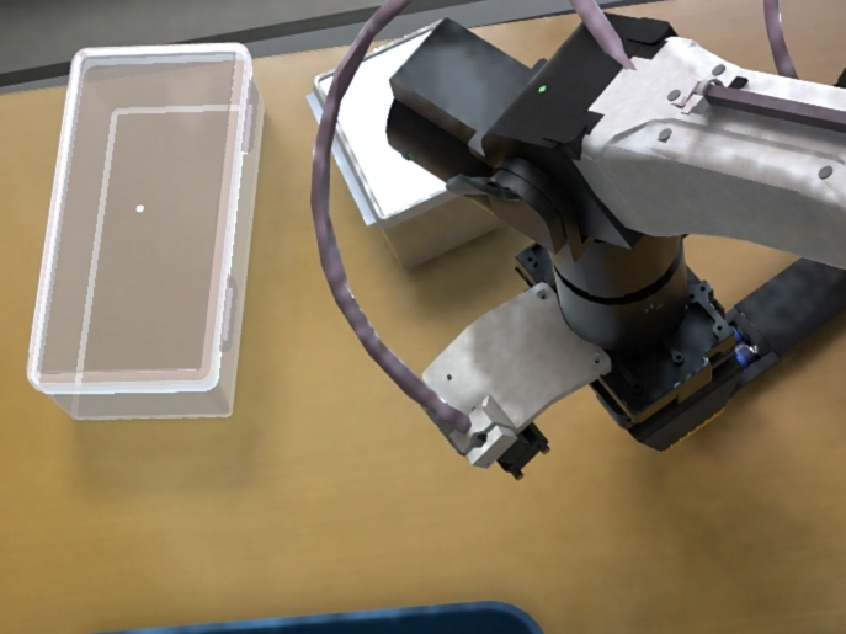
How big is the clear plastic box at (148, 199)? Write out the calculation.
Actual size ~ 19.4 cm
Opposite edges: (126, 418), (165, 45)
Apparent size = sqrt((165 - 126)**2 + (418 - 45)**2) = 375 px
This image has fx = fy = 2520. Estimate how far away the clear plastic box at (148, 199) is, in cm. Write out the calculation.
Depth = focal length * actual size / apparent size = 2520 * 19.4 / 375 = 130.4 cm
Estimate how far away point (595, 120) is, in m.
0.925
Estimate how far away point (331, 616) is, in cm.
118.2
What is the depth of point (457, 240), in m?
1.279
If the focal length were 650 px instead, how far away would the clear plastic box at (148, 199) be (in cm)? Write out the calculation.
Depth = focal length * actual size / apparent size = 650 * 19.4 / 375 = 33.6 cm
